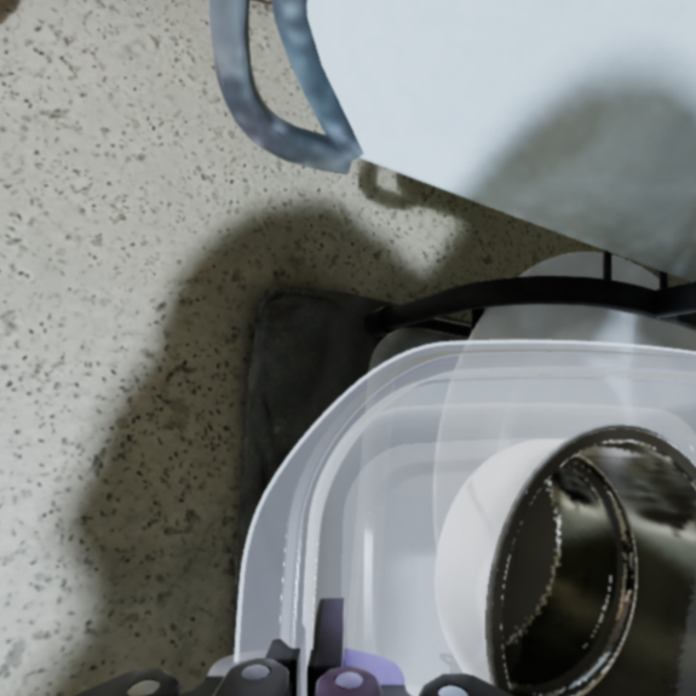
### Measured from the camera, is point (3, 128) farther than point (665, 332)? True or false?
False

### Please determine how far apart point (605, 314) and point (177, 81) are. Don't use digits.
Two hundred ninety-three millimetres

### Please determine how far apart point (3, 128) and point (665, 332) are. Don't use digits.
Four hundred two millimetres

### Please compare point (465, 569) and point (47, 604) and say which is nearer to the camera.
Point (465, 569)

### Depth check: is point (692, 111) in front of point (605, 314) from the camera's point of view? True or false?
True

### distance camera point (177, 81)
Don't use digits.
Two hundred eighty-seven millimetres

